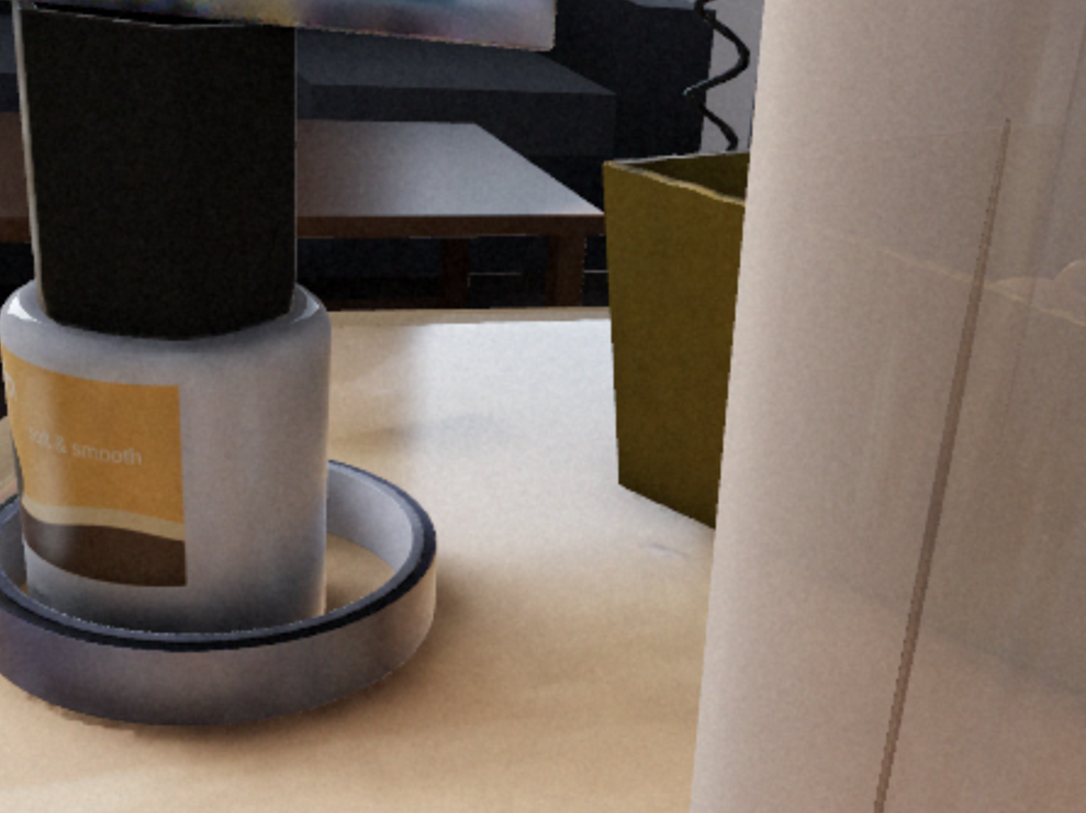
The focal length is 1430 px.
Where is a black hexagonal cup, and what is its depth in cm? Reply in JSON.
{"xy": [196, 118], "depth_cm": 20.4}
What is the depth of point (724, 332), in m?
0.286
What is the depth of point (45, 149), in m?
0.205
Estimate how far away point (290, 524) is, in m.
0.240
